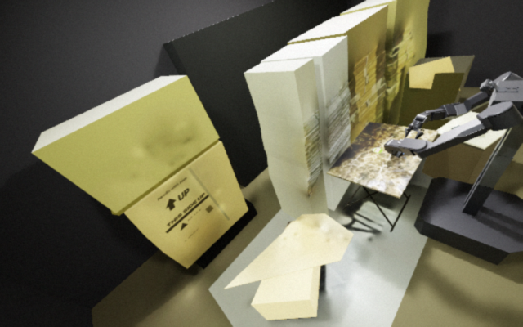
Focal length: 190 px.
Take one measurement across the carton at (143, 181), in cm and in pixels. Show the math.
Physical span ≈ 166.5 cm
Edge pixels: (104, 103), (187, 268)
Apparent span = √((187 − 104)² + (268 − 103)²) = 185 px
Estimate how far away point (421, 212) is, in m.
1.755
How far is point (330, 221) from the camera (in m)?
1.699
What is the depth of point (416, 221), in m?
1.826
